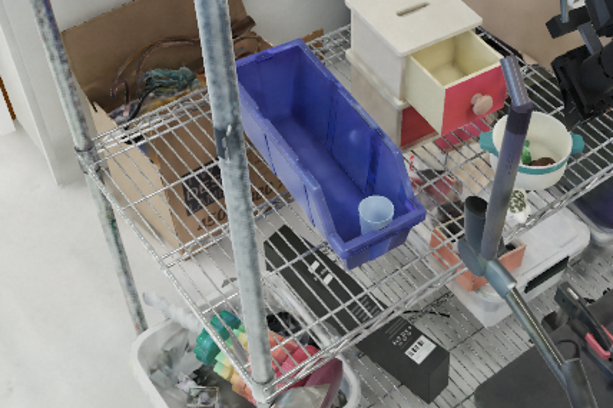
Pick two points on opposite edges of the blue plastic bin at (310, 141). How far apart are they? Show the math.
Real span ≈ 36.8 cm
Edge pixels: (255, 53), (399, 244)
Span in the image = √((399 - 255)² + (244 - 53)²) = 239 px
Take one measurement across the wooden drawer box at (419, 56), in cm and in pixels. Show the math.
Real span ≈ 18.1 cm
Edge pixels: (382, 93), (469, 8)
Span in the image = √((469 - 382)² + (93 - 8)²) = 122 px
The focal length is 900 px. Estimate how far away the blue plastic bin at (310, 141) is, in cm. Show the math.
Depth = focal length · real span / span in the image = 900 · 36.8 / 239 = 138.6 cm
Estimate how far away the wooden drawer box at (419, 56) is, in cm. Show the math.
Depth = focal length · real span / span in the image = 900 · 18.1 / 122 = 133.5 cm
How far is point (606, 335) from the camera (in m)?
1.134
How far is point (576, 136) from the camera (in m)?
1.405
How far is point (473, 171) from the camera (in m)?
1.867
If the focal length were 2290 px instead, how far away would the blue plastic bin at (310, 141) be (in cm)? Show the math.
Depth = focal length · real span / span in the image = 2290 · 36.8 / 239 = 352.6 cm
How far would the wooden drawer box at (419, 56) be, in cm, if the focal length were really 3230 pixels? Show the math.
Depth = focal length · real span / span in the image = 3230 · 18.1 / 122 = 479.2 cm
